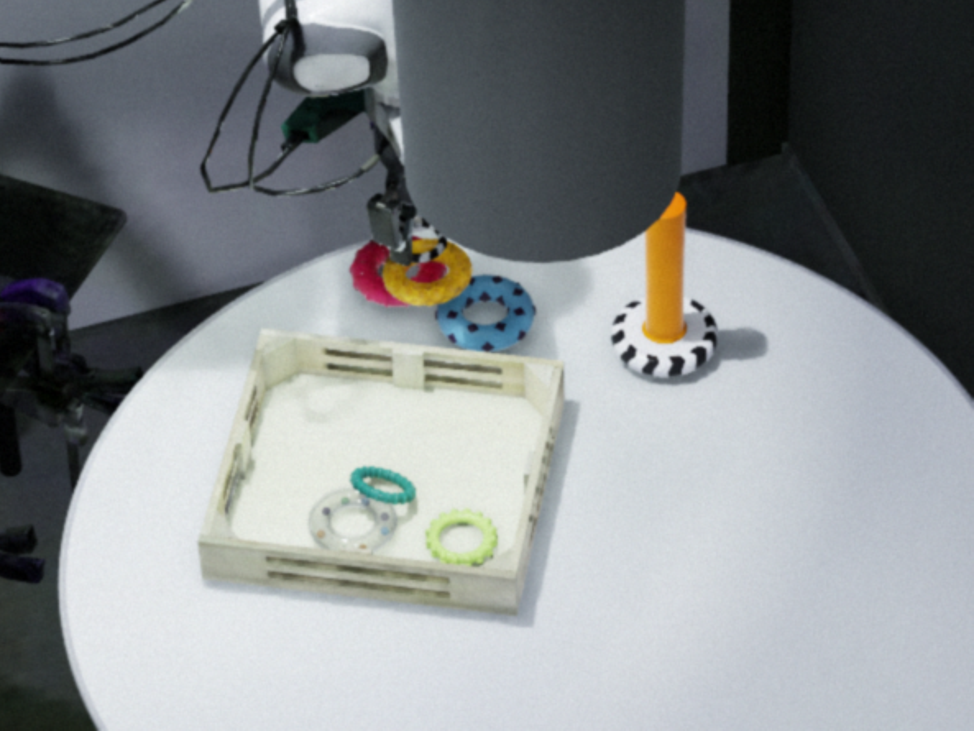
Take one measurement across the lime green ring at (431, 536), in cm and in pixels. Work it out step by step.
Real span ≈ 6.4 cm
Edges: (427, 537), (496, 537)
Apparent span = 496 - 427 = 69 px
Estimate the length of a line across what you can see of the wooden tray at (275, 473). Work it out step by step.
Real span ≈ 30.6 cm
Edges: (225, 451), (545, 489)
Apparent span = √((545 - 225)² + (489 - 451)²) = 322 px
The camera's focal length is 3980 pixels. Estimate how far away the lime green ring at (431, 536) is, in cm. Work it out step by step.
Depth = focal length · real span / apparent span = 3980 · 6.4 / 69 = 369.2 cm
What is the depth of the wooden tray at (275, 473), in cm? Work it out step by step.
Depth = focal length · real span / apparent span = 3980 · 30.6 / 322 = 378.2 cm
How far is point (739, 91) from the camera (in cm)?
557.8
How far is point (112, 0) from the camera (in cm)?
514.2
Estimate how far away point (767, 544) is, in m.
3.705
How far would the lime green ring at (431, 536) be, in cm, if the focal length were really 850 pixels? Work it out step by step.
Depth = focal length · real span / apparent span = 850 · 6.4 / 69 = 78.8 cm
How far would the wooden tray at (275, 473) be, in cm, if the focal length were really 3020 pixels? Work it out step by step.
Depth = focal length · real span / apparent span = 3020 · 30.6 / 322 = 287.0 cm
